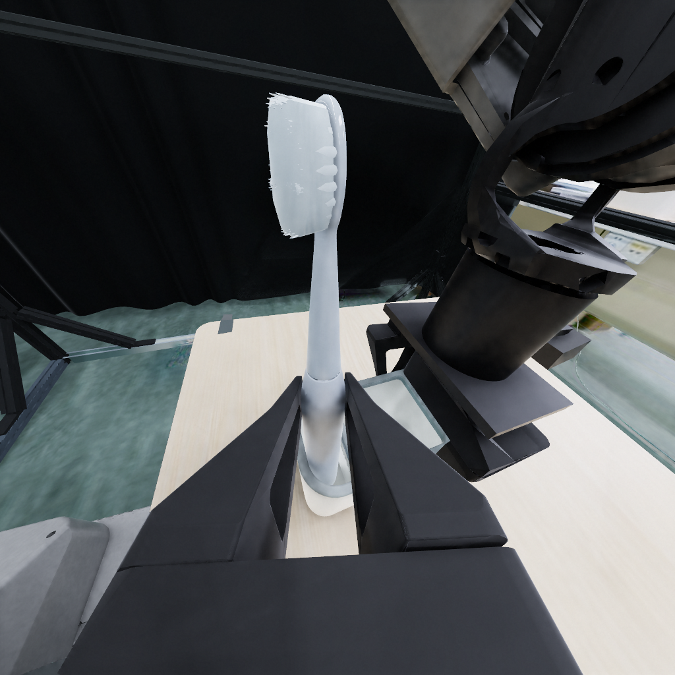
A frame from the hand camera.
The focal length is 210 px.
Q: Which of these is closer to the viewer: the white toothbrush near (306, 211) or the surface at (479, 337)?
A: white toothbrush near (306, 211)
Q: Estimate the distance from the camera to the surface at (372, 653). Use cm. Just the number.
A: 3.0
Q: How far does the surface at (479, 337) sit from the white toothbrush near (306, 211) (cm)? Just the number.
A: 10.1
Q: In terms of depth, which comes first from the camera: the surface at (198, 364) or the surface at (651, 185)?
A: surface at (651, 185)
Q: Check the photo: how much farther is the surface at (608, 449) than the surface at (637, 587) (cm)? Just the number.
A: 9.3
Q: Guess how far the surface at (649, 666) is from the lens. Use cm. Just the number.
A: 16.5
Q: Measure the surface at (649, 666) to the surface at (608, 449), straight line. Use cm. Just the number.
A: 20.4
